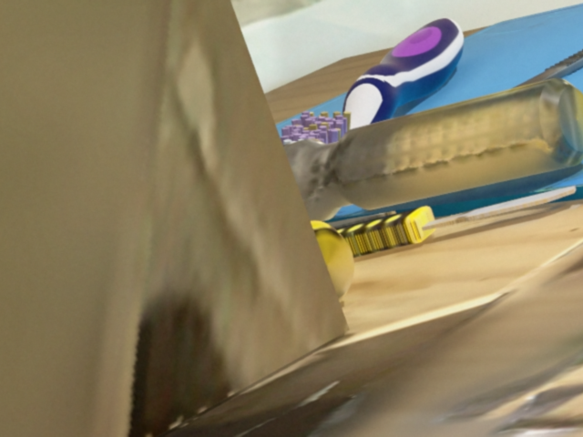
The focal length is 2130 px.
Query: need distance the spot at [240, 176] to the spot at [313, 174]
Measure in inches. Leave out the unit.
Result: 4.1
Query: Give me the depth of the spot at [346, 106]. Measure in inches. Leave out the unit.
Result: 23.6
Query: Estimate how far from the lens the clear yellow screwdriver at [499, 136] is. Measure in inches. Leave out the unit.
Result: 17.9
